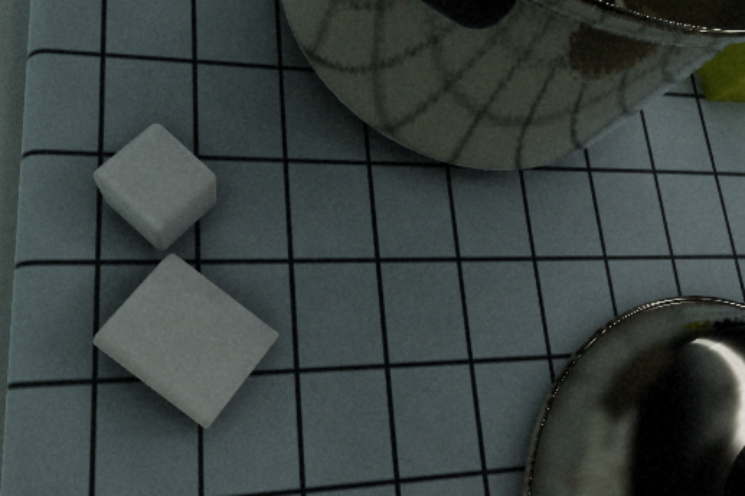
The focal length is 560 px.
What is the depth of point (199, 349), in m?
0.194
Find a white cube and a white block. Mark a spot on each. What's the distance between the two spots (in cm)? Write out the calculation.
White cube: pixel (152, 191), depth ≈ 20.3 cm
White block: pixel (180, 306), depth ≈ 19.6 cm
Difference in the image plane ≈ 4.4 cm
Depth difference = 20.3 - 19.6 = 0.7 cm
Total distance = √(difference in the image plane² + depth difference²) = √(4.4² + 0.7²) = 4.5 cm
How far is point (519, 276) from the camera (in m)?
0.259
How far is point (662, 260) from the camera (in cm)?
27.8
